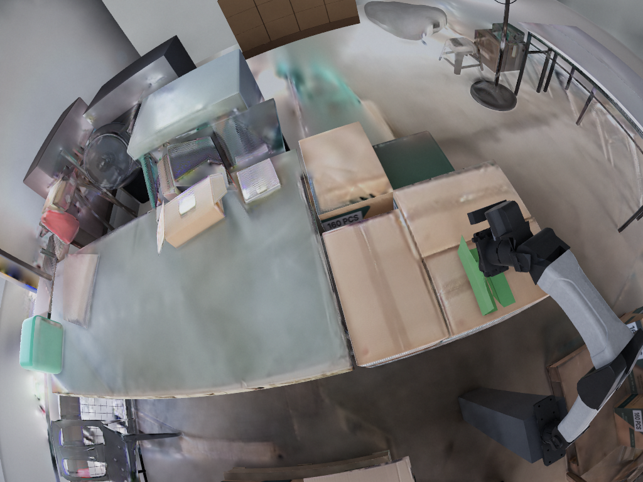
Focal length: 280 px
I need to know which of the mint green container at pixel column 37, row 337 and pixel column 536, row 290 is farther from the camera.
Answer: The mint green container at pixel column 37, row 337
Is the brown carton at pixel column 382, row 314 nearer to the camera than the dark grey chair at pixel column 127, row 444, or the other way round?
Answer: The brown carton
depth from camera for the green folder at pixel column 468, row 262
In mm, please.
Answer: 695 mm
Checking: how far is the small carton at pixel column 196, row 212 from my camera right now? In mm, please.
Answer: 1043 mm
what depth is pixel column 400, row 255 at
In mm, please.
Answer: 851 mm
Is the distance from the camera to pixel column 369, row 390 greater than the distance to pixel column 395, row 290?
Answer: Yes
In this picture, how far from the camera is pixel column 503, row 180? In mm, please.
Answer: 858 mm
